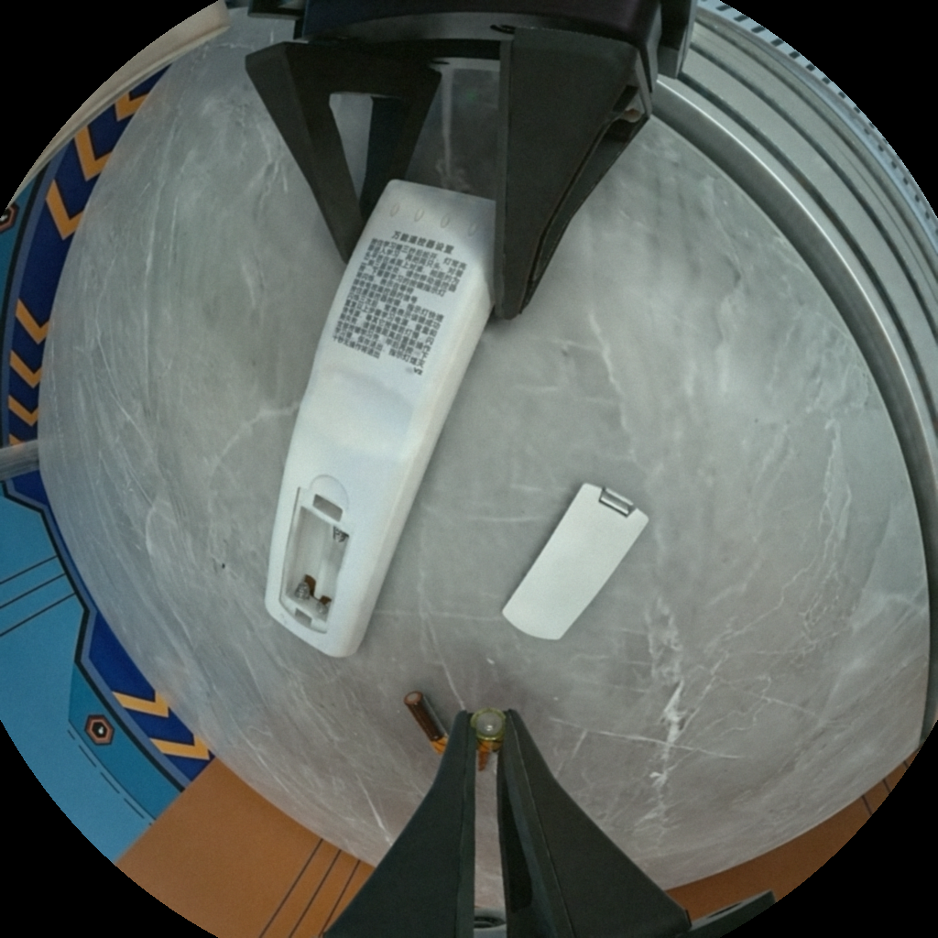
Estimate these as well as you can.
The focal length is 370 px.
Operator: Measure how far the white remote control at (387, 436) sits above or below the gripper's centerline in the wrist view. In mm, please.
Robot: up: 78 millimetres
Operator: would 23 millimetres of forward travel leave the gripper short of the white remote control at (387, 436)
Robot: yes
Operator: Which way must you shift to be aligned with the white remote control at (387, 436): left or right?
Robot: left
